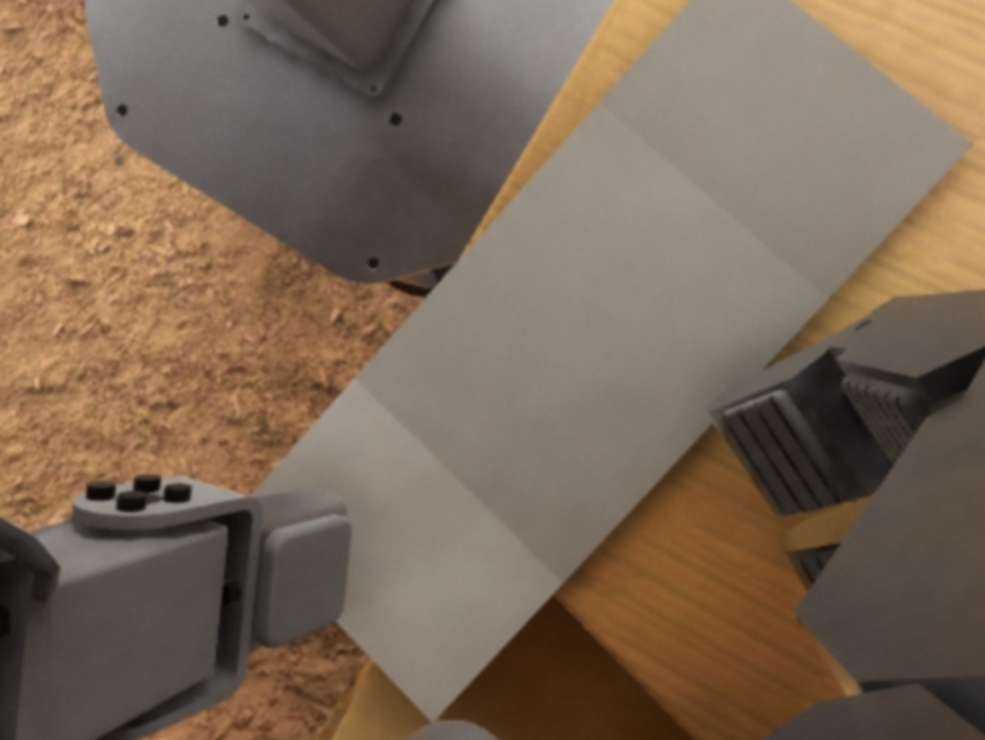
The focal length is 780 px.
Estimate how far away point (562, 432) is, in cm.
16.5
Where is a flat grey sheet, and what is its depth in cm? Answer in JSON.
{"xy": [785, 193], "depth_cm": 16.0}
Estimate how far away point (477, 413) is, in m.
0.168
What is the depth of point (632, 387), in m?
0.163
